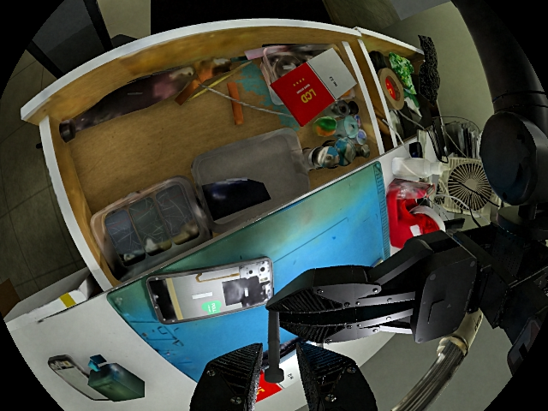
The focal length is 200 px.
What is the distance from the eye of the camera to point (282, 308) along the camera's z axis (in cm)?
15.2

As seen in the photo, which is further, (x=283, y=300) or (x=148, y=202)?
(x=148, y=202)

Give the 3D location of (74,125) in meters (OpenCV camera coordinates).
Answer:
(-0.297, -0.119, 0.177)

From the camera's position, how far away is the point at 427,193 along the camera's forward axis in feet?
0.91

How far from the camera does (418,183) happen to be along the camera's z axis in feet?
1.00

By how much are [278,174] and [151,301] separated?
27.1cm

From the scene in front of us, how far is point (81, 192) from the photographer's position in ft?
0.67

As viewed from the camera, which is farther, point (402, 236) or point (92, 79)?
point (402, 236)

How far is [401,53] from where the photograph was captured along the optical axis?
42.4 cm

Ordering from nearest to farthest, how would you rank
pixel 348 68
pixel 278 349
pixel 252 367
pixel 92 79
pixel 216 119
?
pixel 252 367, pixel 278 349, pixel 92 79, pixel 216 119, pixel 348 68

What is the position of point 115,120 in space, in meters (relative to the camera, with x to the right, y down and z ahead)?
(-0.236, -0.127, 0.217)

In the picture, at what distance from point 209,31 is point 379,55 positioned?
0.49 meters

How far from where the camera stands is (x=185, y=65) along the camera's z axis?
9.22 inches

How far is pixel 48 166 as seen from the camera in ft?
0.46

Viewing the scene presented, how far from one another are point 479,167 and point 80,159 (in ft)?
2.76

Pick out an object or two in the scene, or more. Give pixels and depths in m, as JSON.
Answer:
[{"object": "red tape dispenser", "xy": [405, 211], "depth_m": 0.324}, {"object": "grey screwdriver", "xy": [276, 373], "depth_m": 0.094}, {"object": "white bottle", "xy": [416, 169], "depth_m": 0.301}, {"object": "open silver smartphone", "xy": [248, 282], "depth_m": 0.233}]

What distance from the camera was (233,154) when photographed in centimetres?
30.4

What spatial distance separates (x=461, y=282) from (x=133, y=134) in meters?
0.40
